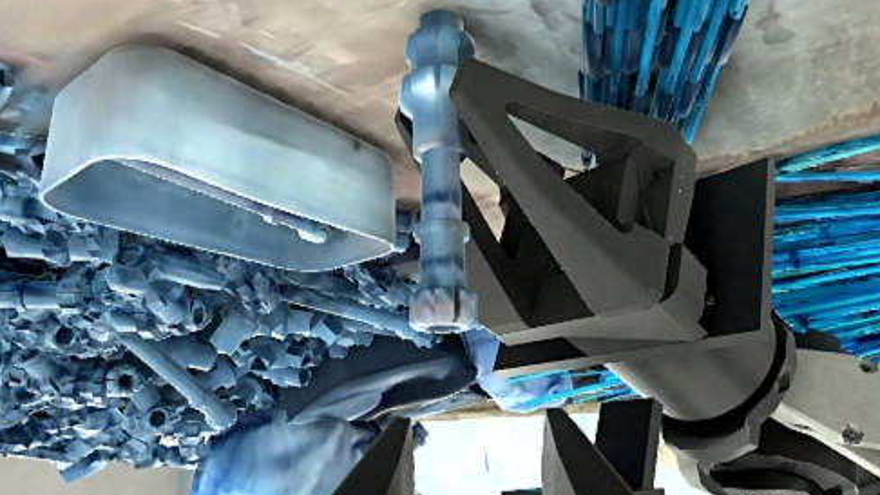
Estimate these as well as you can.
How far is the blue-grey rod @ column 440, row 242 from me, looking through this camera, in inches? Format: JSON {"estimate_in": 6.8}
Please check if the fingers are aligned to the blue-grey rod @ column 440, row 242 within 0.9 in. Format: JSON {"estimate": true}
Tell me the along-axis distance from the gripper's tips to the blue-grey plastic hub @ column 420, row 91. Report lengths in inches. Format: JSON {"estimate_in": 3.8}
Tell me how to nudge the arm so it's aiming right at the small plastic tub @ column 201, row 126. Report lengths in inches. Format: JSON Use signs: + is right and up. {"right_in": -3.3, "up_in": 0.7}
L/R offset to the blue-grey plastic hub @ column 420, row 91 from the tips, in inches? Format: JSON Count right as positive. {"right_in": -0.6}
